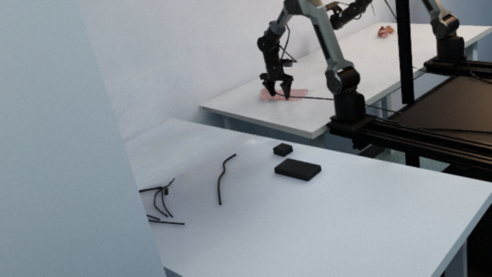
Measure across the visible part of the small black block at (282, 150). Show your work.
Physical size ~ 5.9 cm
Opposite edges: (273, 150), (292, 150)
Size in the image = 292 - 273 = 19 px
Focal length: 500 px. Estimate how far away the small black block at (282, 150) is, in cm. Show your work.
Depth = focal length * physical size / size in the image = 500 * 5.9 / 19 = 155.3 cm
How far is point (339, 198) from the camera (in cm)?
122.7
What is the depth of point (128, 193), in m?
0.959
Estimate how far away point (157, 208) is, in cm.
134.3
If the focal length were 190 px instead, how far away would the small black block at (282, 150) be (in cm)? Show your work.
Depth = focal length * physical size / size in the image = 190 * 5.9 / 19 = 59.0 cm
